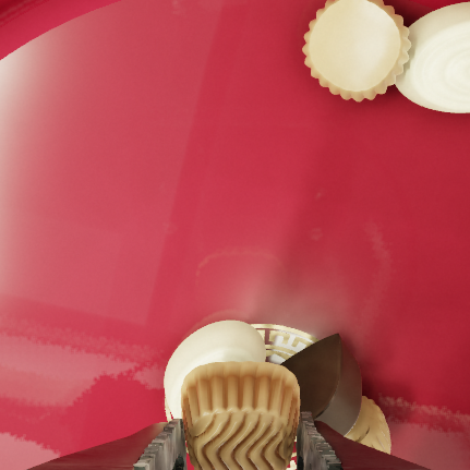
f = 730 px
Align with the small caramel chocolate at pixel x=362, y=57: left or right?
Answer:
right
How far should the end effector advance along its axis to be level with the small caramel chocolate at pixel x=362, y=57? Report lengths in centimetres. Just the number.
Answer:
1.3
